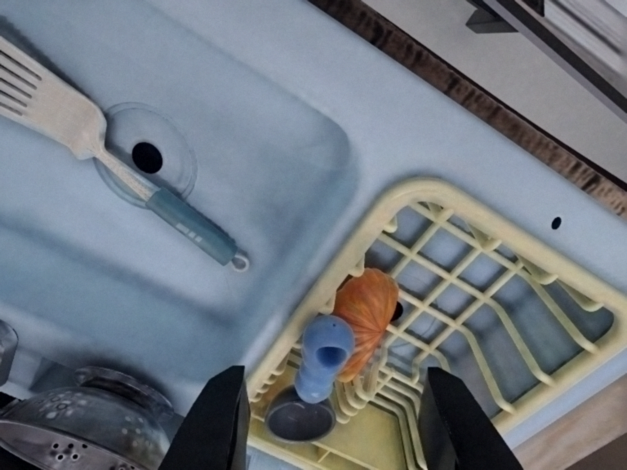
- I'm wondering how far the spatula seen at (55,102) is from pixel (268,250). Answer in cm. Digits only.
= 13.8
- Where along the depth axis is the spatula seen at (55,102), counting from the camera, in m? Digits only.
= 0.199
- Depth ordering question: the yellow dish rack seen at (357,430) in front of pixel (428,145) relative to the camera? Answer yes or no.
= No
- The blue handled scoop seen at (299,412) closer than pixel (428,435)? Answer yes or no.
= No
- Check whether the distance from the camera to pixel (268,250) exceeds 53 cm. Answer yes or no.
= No
